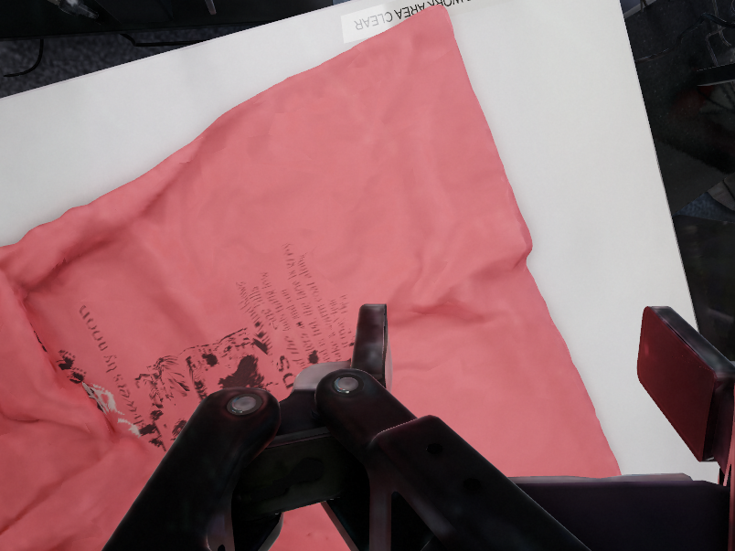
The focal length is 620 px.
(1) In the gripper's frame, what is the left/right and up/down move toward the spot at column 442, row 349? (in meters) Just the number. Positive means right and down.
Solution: (0.005, 0.141)
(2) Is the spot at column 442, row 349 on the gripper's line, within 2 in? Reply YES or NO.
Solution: NO
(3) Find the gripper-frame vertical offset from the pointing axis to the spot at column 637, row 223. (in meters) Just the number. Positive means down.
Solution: 0.058
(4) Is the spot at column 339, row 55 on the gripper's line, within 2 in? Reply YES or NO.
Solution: NO
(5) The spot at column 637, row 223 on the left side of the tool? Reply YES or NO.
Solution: NO
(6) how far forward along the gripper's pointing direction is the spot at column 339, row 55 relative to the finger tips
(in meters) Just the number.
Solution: 0.282
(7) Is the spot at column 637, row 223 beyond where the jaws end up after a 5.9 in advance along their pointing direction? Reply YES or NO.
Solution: YES
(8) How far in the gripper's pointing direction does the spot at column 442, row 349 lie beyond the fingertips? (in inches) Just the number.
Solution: 10.3
